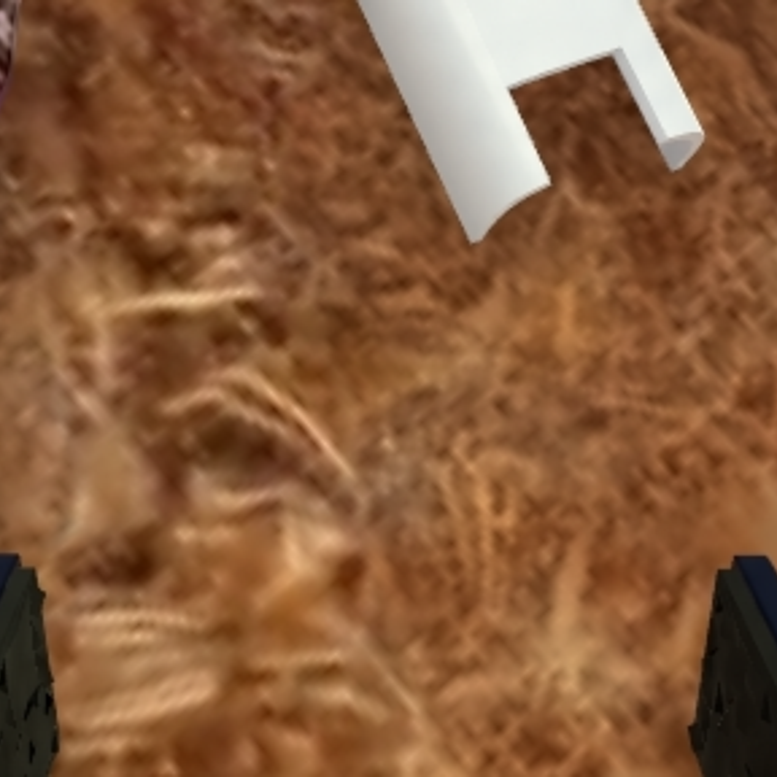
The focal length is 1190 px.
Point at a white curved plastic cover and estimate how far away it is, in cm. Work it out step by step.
Position in the image: (511, 44)
Endpoints: (418, 131), (649, 24)
Span in the image = √((649 − 418)² + (131 − 24)²) = 255 px
Actual span ≈ 4.4 cm
Depth = focal length × actual span ÷ span in the image = 1190 × 4.4 ÷ 255 = 20.5 cm
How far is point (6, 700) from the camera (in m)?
0.119
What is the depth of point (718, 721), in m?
0.130
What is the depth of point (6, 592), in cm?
12.6
